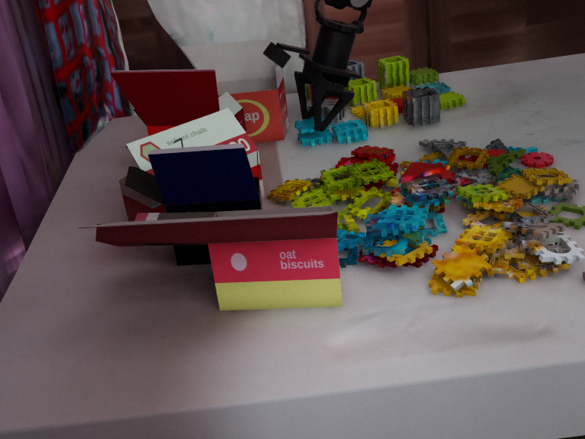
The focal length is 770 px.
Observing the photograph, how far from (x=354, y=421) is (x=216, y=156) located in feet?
1.099

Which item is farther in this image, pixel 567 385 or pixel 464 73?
pixel 464 73

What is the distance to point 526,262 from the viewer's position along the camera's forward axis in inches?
32.67

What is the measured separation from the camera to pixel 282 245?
789mm

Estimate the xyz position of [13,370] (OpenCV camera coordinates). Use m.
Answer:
(-0.282, 0.152, 0.778)

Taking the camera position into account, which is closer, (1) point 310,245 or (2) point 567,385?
(2) point 567,385

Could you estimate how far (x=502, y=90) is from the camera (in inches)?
53.88

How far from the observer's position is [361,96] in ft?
4.483

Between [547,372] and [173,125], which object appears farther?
[173,125]

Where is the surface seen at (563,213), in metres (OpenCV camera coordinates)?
(0.331, -0.007, 0.939)

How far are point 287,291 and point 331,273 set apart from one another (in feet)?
0.173

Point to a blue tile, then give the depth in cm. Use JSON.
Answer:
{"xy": [412, 223], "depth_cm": 85.7}

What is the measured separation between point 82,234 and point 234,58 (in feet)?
1.421

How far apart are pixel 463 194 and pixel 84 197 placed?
1.840ft

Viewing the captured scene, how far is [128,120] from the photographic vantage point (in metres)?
1.458

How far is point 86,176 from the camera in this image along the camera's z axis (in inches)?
48.34

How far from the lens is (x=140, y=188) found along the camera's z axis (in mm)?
896

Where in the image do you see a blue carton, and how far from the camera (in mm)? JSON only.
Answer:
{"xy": [232, 181], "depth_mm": 878}

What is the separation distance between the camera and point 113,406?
709 millimetres
